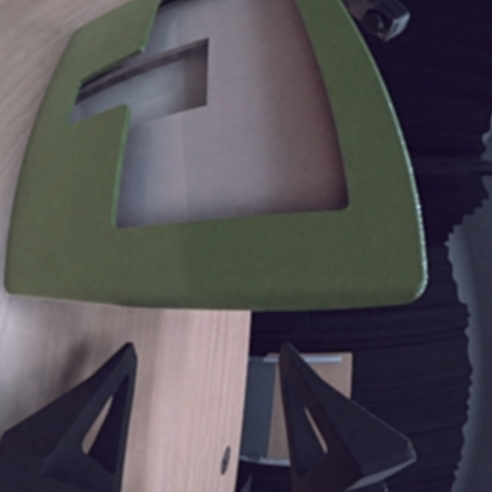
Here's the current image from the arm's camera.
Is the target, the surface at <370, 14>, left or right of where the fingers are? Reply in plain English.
From what I can see, right.

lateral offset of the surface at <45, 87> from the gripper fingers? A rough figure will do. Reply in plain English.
My estimate is 8 cm to the left.

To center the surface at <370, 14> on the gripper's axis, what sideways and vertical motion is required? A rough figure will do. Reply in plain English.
The gripper should go 11 cm to the right and 19 cm up.

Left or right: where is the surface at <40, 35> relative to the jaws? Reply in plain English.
Easy: left.

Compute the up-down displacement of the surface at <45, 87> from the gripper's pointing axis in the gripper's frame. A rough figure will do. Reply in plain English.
Offset is 12 cm up.

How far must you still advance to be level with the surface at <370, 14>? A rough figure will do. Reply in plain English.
Something like 9 cm.

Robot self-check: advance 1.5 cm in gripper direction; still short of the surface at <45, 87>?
Yes.

